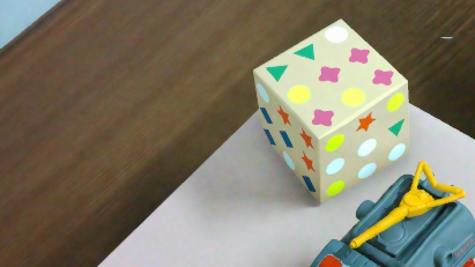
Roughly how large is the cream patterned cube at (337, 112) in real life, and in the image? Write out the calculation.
True size ≈ 7.7 cm
Endpoints: (297, 44), (374, 174)
Apparent size = √((374 − 297)² + (174 − 44)²) = 151 px
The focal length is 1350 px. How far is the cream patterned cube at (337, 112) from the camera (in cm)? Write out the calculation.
Distance = focal length × true size / apparent size = 1350 × 7.7 / 151 = 68.8 cm
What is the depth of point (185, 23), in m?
0.91
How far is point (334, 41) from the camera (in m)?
0.68
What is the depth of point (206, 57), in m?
0.89
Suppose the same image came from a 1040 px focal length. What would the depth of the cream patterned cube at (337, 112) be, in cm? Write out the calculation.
Distance = focal length × true size / apparent size = 1040 × 7.7 / 151 = 53.0 cm
